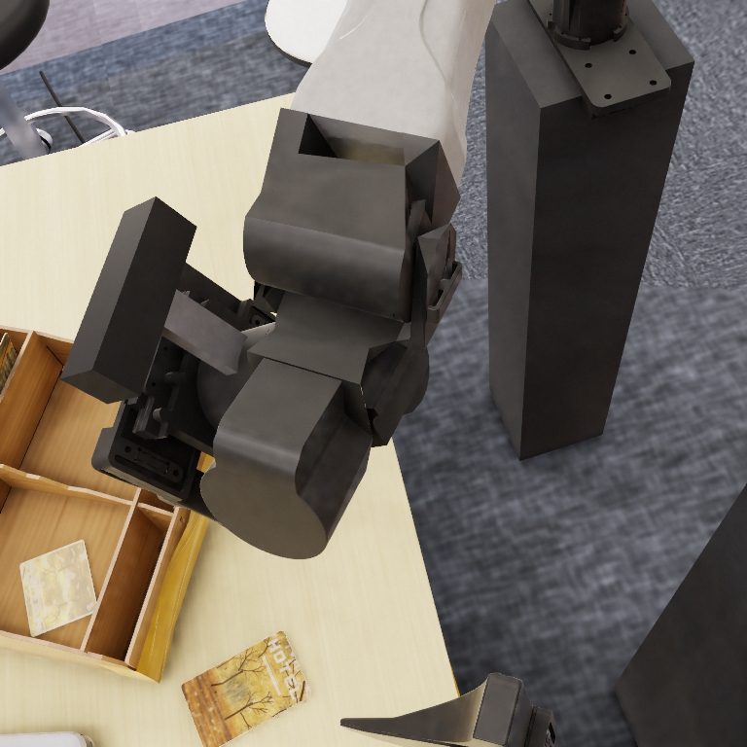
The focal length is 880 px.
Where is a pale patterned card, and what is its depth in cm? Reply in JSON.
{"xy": [63, 581], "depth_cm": 54.7}
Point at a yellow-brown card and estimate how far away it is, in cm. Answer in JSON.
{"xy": [215, 709], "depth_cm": 55.2}
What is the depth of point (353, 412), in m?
0.357
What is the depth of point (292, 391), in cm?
34.2
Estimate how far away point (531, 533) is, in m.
1.343
